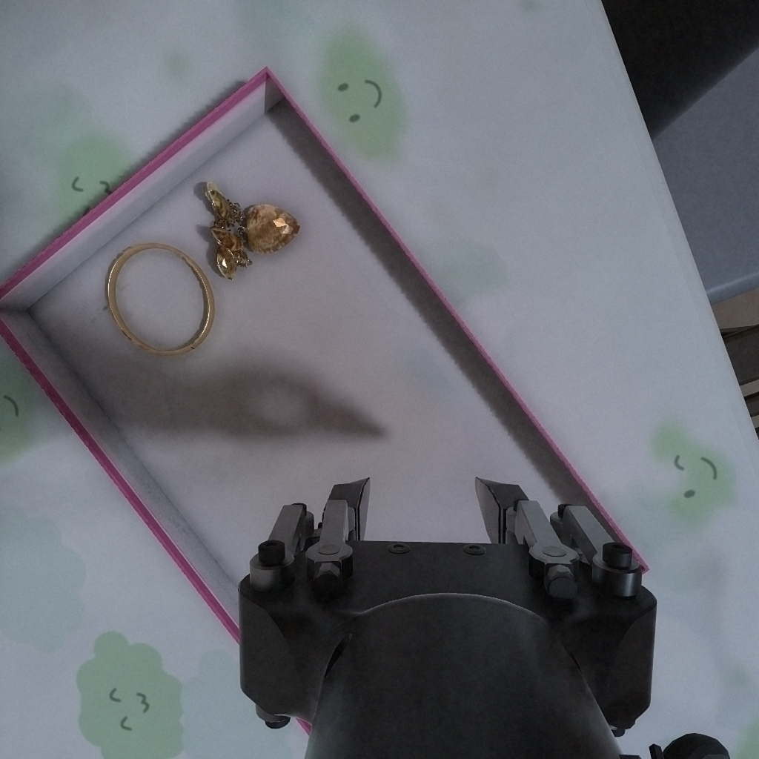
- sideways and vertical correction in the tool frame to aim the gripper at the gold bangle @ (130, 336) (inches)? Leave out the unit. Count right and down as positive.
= -6.3, -2.5
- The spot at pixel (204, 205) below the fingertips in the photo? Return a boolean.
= False
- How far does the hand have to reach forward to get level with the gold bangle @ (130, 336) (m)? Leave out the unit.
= 0.057
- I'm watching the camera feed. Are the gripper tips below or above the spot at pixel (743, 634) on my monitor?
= Above
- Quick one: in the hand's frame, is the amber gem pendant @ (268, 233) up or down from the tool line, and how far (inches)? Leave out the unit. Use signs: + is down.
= -4.7
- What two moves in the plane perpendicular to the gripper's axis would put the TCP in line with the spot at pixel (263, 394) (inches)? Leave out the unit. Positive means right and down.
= -3.4, -1.2
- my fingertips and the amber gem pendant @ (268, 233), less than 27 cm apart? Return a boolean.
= True
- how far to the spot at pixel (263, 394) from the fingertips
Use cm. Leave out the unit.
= 11.0
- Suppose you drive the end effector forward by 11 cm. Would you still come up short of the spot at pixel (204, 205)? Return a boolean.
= False
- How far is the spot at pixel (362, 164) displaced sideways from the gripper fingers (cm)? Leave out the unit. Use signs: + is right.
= -3.2
